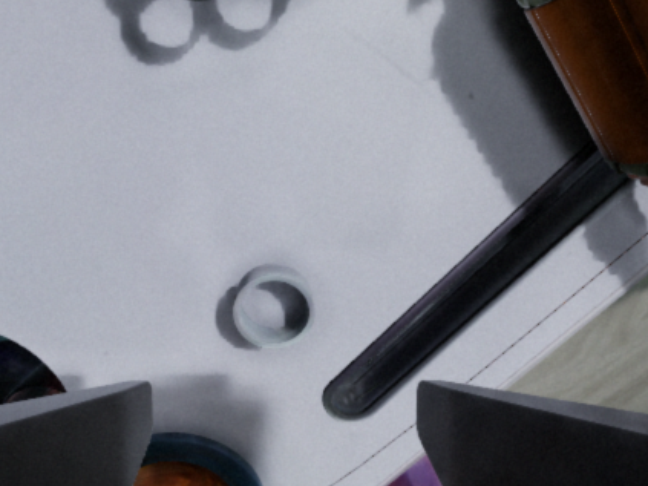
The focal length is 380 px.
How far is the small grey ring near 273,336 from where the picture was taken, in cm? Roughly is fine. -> Roughly 13 centimetres.
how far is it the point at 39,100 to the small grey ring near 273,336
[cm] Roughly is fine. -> They're about 11 centimetres apart.
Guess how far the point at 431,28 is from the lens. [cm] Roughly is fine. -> Roughly 11 centimetres.
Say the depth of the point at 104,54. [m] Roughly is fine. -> The point at 104,54 sits about 0.10 metres away.
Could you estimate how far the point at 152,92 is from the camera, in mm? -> The camera is 107 millimetres from the point at 152,92.
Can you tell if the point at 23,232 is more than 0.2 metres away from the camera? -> No.
